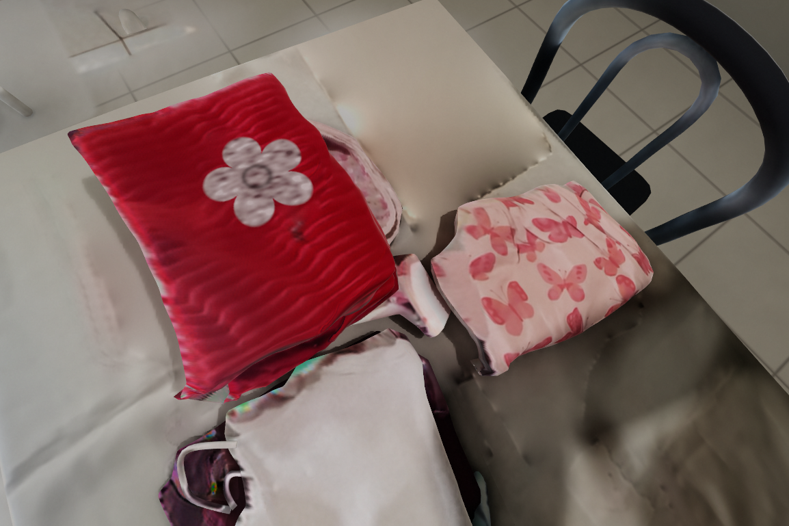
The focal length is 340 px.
### Compared to 10 cm, is the red ribbed cloth at (255, 255) wider?
A. Yes
B. No
A. Yes

### What's the overall length of the red ribbed cloth at (255, 255)?
A. 10.8 cm
B. 27.7 cm
C. 17.3 cm
D. 44.4 cm
B. 27.7 cm

### Which object lies further away from the lens, the red ribbed cloth at (255, 255) or the pink butterfly print garment at (496, 273)?
A. the red ribbed cloth
B. the pink butterfly print garment
B. the pink butterfly print garment

### What's the camera depth reading for the white garment at (364, 465)?
A. 14.9 cm
B. 58.7 cm
C. 29.5 cm
C. 29.5 cm

### In this picture, how far from the camera is the black chair at (741, 56)?
A. 17.3 cm
B. 30.6 cm
B. 30.6 cm

